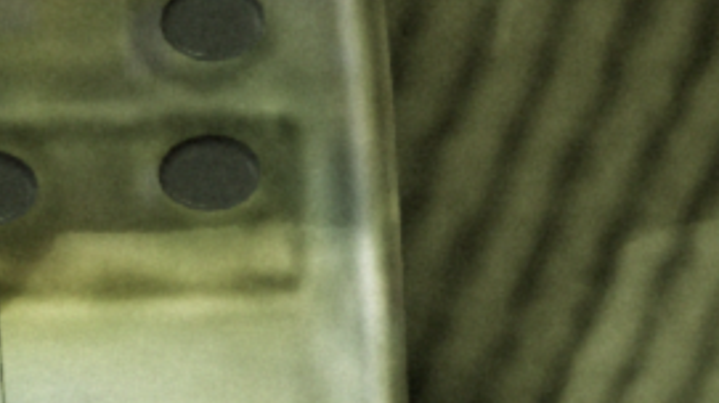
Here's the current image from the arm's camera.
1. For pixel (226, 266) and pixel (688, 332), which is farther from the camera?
Pixel (688, 332)
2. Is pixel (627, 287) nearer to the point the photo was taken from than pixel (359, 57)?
No
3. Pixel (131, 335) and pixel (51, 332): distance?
0.4 centimetres
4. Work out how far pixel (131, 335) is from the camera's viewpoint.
9.5 centimetres
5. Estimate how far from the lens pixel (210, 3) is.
8.9 centimetres
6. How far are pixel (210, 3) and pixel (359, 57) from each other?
0.9 centimetres
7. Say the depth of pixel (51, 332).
9.5 centimetres
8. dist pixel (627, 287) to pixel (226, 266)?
4.0 centimetres
